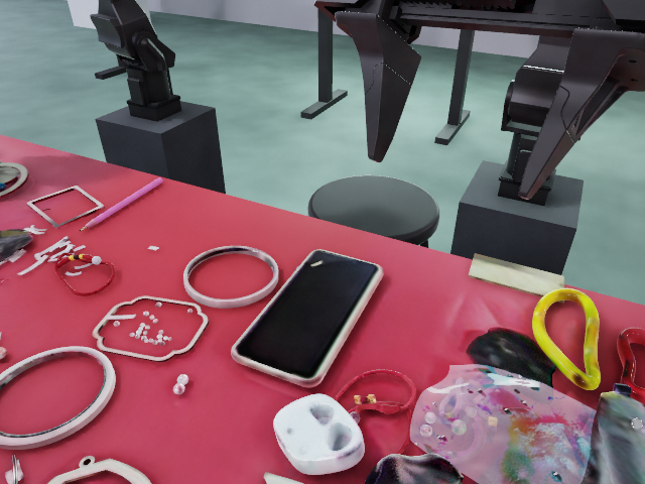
What's the z-distance of the phone @ (325, 280) from the camera in cm? Just the number.
Answer:
47
How much distance lies between the surface at (560, 356) and the iridescent bag @ (509, 441), point to point in cm? Just the number.
Answer:
10
Distance from camera to the surface at (560, 356): does it exceed 20 centimeters?
Answer:
yes
Of the pink stick @ (89, 225) and the white block @ (323, 436), which lies nearer to the camera?
Answer:
white block
What's the distance between the white block @ (323, 436) and the pink stick @ (89, 225) in cm? Just the number.
Answer:
38
Is the iridescent bag @ (509, 441) nearer to the camera than the surface at (205, 338), or the other way round?
Answer:
iridescent bag @ (509, 441)
Looking at this photo, is the surface at (102, 326) farther from the camera than the surface at (129, 455)?
Answer:
yes
